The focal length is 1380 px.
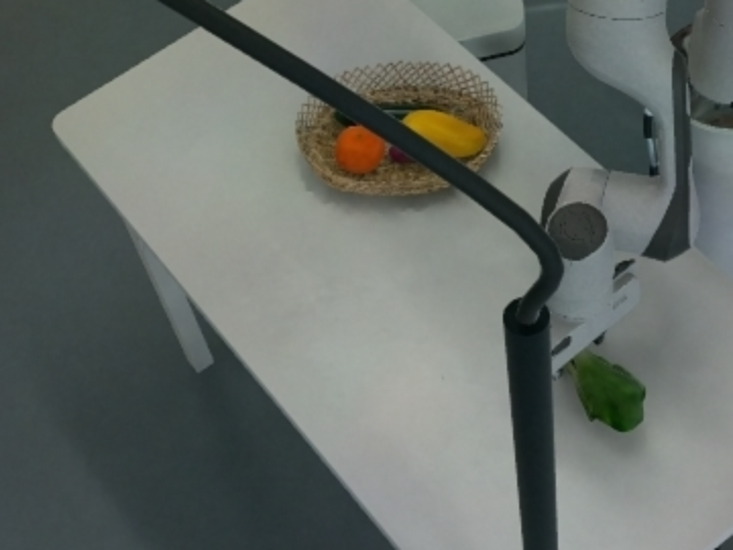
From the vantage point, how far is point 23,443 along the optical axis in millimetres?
2778

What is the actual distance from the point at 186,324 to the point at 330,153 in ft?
2.326

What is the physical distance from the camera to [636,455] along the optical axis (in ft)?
5.803

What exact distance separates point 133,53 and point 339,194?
1453 millimetres

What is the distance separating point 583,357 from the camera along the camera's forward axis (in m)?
1.809

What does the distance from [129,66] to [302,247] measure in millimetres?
1474

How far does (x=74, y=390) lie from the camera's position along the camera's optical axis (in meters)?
2.834

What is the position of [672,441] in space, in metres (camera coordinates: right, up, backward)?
(0.395, -0.214, -1.773)

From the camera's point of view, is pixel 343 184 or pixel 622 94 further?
pixel 622 94

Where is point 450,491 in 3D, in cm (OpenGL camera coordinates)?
(10.9, -28.0, -177.3)

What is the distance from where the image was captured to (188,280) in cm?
201.8

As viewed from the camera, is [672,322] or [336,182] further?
[336,182]

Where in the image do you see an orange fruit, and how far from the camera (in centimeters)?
(353,139), 205.1 centimeters

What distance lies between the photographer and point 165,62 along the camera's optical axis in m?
2.275

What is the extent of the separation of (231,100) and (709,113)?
2.442 feet

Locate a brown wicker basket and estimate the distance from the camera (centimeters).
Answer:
(436, 94), 211.9 centimeters

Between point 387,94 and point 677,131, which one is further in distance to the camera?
point 387,94

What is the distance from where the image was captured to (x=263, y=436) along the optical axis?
2.715 metres

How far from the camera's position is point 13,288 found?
9.856ft
